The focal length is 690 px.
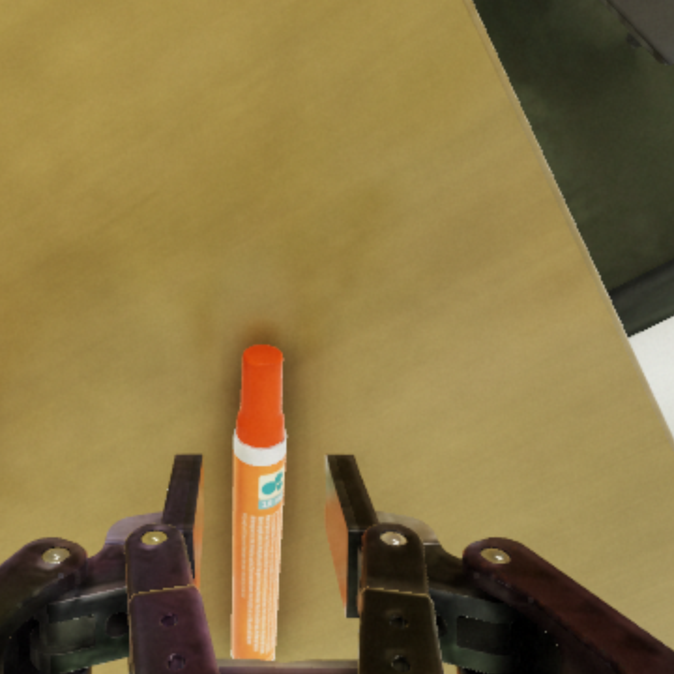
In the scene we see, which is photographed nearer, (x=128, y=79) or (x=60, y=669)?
(x=60, y=669)

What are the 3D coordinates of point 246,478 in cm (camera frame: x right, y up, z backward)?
(-2.9, -4.3, -21.7)

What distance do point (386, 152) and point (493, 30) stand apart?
0.795 meters

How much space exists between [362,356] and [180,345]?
0.056 meters

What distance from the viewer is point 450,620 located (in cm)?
14.1

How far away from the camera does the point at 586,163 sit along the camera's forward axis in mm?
990

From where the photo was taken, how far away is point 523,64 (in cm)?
90.9

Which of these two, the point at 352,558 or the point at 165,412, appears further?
the point at 165,412

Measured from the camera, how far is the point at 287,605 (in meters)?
0.269

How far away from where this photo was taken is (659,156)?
3.278 ft

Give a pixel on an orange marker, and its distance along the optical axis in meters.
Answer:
(251, 615), 0.245 meters

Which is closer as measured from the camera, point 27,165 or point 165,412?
point 27,165

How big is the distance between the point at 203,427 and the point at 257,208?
0.077 metres

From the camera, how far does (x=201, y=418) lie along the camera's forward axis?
223 millimetres

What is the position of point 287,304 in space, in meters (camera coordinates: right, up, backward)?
(-0.015, 0.010, -0.207)

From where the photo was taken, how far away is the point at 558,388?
0.771ft

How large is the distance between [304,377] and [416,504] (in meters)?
0.066

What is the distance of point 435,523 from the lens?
257 mm
